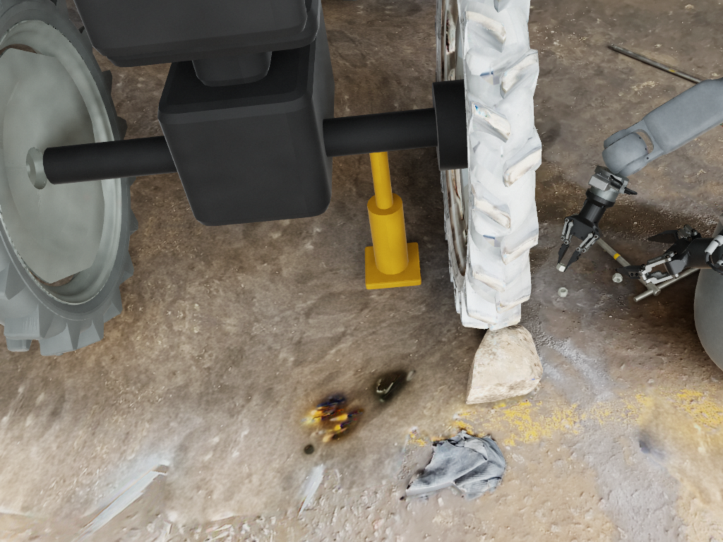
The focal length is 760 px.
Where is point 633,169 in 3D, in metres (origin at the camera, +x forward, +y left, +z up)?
(1.656, -0.596, 0.222)

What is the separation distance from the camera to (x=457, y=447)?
5.073ft

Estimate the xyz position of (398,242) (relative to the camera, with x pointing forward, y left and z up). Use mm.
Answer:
(1830, -90, 69)

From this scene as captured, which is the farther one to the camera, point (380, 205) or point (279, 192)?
point (380, 205)

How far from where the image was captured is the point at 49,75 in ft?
5.629

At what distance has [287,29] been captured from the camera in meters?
1.241

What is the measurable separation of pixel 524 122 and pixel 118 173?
0.909 metres

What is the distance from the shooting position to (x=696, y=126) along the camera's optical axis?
5.260 ft

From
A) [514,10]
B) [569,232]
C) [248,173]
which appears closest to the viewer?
[514,10]

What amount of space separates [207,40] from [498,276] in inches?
25.20

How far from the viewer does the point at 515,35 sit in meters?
1.223

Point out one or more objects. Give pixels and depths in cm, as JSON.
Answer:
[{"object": "grey rag", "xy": [485, 461], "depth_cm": 151.2}, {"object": "beige stone", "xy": [496, 358], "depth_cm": 160.3}]

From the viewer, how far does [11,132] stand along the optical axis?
5.260 feet

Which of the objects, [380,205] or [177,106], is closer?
[177,106]

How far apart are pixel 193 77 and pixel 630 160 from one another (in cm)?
94.3

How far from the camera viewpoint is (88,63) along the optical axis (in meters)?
1.862

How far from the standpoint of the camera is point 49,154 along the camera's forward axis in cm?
166.0

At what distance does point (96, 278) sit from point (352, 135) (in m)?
0.735
